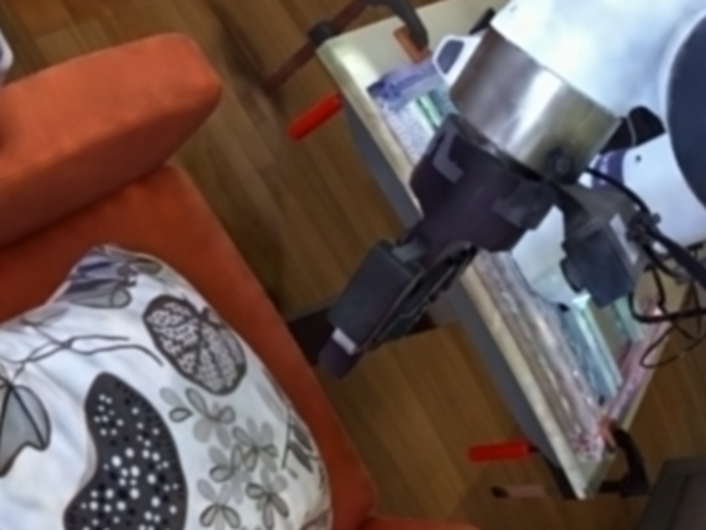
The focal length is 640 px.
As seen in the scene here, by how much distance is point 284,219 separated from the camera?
1503mm

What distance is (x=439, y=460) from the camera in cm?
161.2

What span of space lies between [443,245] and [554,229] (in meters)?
0.333

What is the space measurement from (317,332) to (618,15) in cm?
72.1

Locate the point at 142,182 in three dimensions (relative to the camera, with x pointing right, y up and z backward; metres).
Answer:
(-0.257, 0.104, -0.758)

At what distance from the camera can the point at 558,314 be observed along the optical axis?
2.450 ft

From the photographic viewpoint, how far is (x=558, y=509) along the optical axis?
1900 millimetres

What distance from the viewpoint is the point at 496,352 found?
73.7cm

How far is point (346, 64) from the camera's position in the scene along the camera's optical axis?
0.658 meters

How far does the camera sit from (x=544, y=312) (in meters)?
0.691

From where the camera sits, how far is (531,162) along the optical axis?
31.1cm

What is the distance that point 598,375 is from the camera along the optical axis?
0.744m

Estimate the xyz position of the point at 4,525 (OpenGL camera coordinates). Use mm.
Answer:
(-237, -181, -371)

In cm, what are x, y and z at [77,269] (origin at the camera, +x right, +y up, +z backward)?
(-26.7, -0.3, -58.5)
